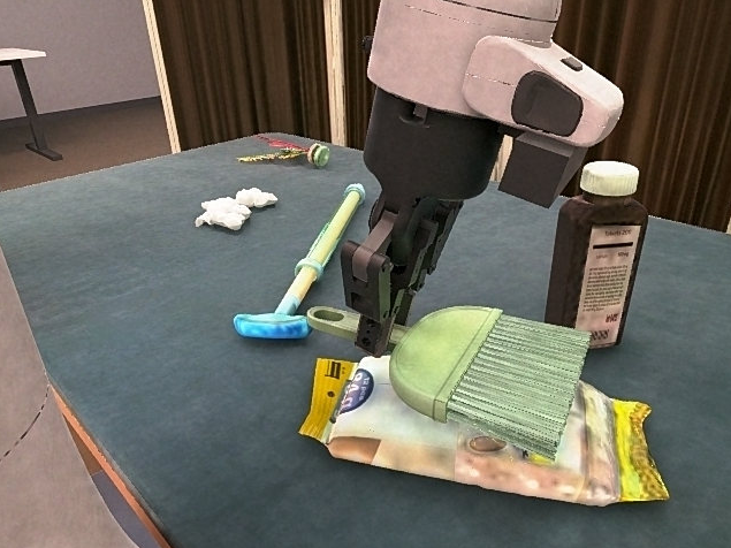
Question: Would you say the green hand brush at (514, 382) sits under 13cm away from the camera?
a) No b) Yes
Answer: a)

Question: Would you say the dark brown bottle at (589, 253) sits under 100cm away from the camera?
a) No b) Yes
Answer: b)

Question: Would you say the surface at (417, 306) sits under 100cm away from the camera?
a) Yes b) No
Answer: a)

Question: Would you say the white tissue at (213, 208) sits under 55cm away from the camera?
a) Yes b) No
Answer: b)

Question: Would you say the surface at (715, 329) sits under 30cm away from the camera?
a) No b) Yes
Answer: a)

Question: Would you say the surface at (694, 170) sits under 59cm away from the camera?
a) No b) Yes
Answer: a)

